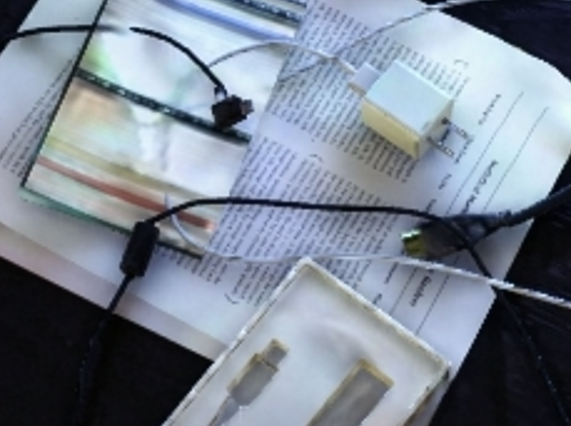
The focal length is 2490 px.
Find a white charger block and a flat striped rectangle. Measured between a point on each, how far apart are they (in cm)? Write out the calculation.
White charger block: at (417, 120), depth ~ 125.1 cm
Flat striped rectangle: at (125, 138), depth ~ 126.2 cm
Gap across the image ~ 14.9 cm
Depth gap = 126.2 - 125.1 = 1.1 cm
Distance = sqrt(gap across the image**2 + depth gap**2) = sqrt(14.9**2 + 1.1**2) = 14.9 cm
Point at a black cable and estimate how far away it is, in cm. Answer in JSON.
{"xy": [140, 242], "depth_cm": 123.2}
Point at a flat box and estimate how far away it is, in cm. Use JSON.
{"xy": [340, 407], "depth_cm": 121.9}
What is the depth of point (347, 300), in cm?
122.8
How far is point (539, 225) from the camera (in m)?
1.269
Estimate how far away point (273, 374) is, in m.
1.221
